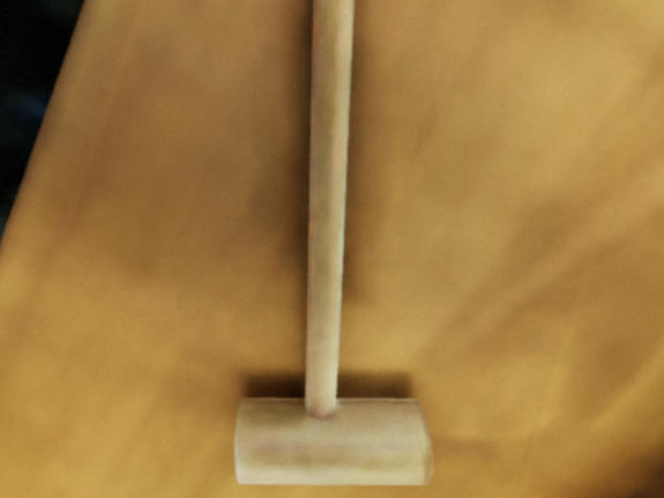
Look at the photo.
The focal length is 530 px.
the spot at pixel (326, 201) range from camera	15 cm
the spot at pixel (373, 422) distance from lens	18 cm
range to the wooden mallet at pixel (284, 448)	17 cm
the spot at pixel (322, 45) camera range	13 cm
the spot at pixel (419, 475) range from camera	18 cm
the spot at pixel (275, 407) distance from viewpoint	18 cm
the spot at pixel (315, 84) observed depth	14 cm
